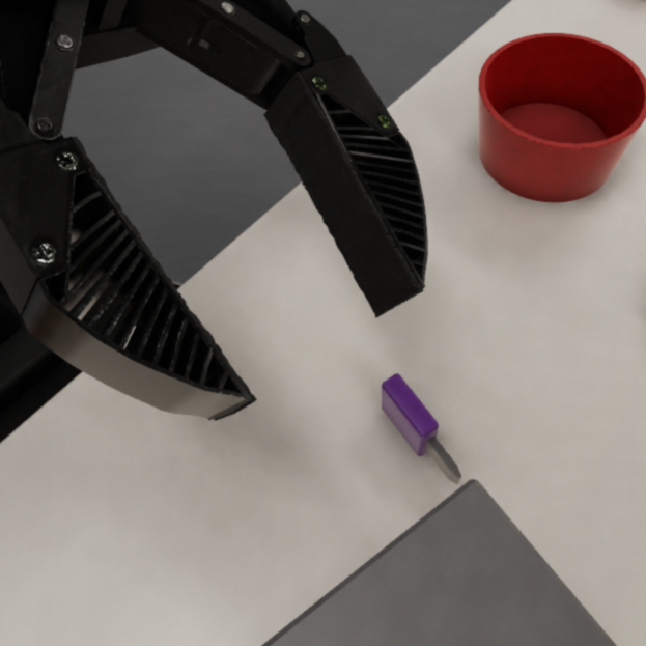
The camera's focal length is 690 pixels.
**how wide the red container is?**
3.0 in

